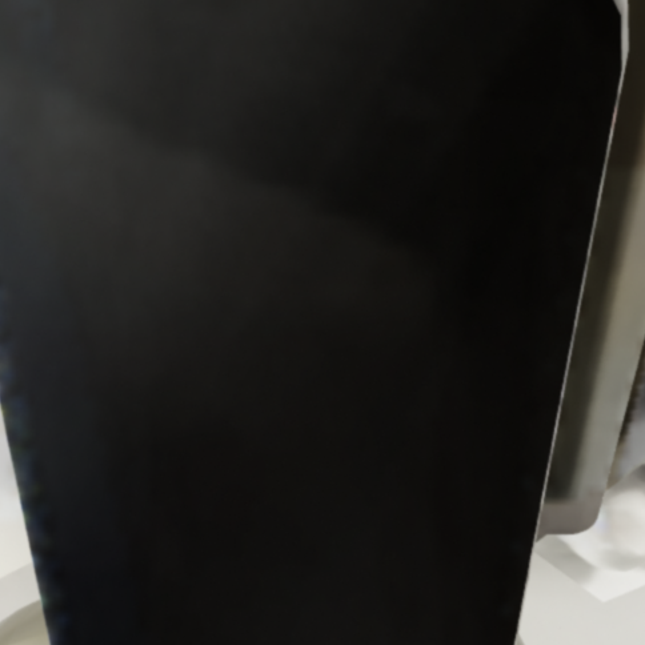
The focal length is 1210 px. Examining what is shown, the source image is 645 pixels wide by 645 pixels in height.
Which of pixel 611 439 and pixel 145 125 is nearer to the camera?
pixel 145 125

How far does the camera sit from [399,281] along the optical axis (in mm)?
67

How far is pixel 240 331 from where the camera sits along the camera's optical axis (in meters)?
0.071

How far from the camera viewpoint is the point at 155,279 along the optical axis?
0.069m

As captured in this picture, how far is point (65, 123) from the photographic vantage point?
63mm

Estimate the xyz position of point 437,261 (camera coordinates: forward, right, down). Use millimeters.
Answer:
(66, 6, -3)

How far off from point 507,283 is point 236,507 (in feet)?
0.084

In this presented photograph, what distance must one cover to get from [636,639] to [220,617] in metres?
0.140

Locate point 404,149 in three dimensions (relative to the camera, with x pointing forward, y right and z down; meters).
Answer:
(0.062, 0.004, -0.009)

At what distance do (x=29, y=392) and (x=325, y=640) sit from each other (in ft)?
0.096

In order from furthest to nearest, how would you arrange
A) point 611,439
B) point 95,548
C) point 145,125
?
point 611,439
point 95,548
point 145,125

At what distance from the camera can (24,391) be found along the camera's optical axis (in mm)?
76

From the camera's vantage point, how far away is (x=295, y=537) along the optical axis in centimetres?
8.2

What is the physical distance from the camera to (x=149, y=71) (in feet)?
0.199

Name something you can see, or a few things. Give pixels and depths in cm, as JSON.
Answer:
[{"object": "black remote control", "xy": [280, 67], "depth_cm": 6.0}]

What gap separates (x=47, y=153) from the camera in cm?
6.4

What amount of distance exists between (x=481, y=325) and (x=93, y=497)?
30 millimetres
